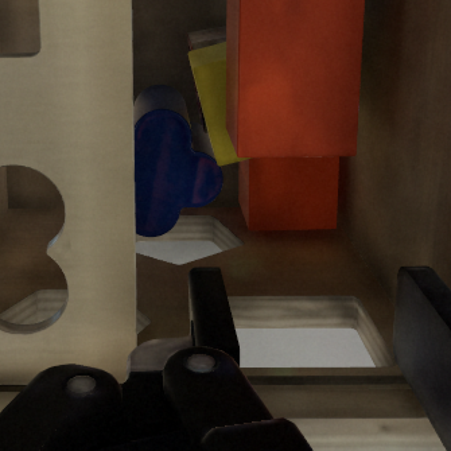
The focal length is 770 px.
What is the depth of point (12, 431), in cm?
10.2
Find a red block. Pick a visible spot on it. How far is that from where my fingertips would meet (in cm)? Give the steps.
Where the fingertips would meet: at (307, 304), depth ~ 16.7 cm
Red block: at (269, 18), depth ~ 18.1 cm
Forward = object depth - fingertip depth = 18.1 - 16.7 = 1.4 cm
Right of the fingertips ~ -0.6 cm
Down from the fingertips ~ -6.4 cm
Distance = sqrt(forward**2 + right**2 + down**2) = sqrt(1.4**2 + (-0.6)**2 + (-6.4)**2) = 6.6 cm
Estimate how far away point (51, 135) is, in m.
0.159
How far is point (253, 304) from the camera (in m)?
0.218
